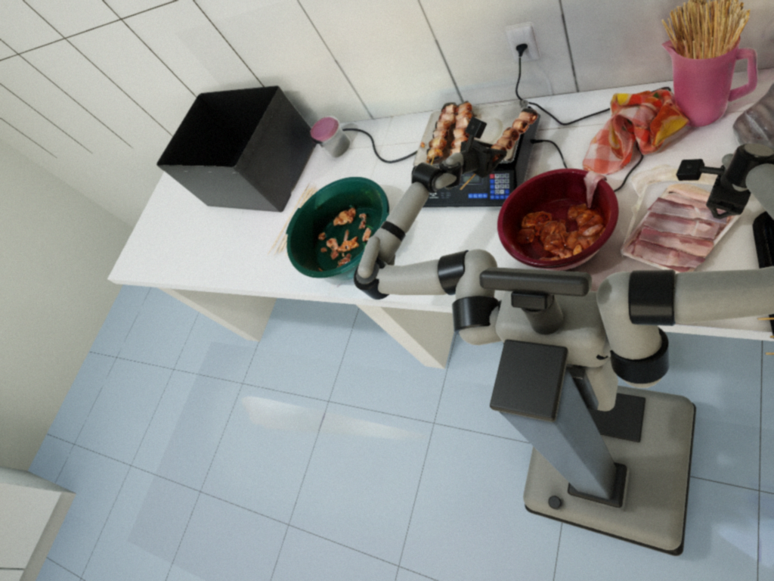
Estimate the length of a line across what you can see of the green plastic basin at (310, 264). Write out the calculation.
True span ~ 36.2 cm
Opposite edges: (306, 276), (362, 177)
Apparent span = sqrt((362 - 306)**2 + (276 - 177)**2) = 114 px
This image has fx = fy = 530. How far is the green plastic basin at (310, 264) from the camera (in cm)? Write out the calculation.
Distance from the camera = focal length * true span / apparent span = 530 * 36.2 / 114 = 168.3 cm
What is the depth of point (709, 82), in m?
1.219
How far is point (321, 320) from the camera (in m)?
2.783
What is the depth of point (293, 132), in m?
1.915
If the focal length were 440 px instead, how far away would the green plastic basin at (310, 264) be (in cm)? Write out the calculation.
Distance from the camera = focal length * true span / apparent span = 440 * 36.2 / 114 = 139.7 cm
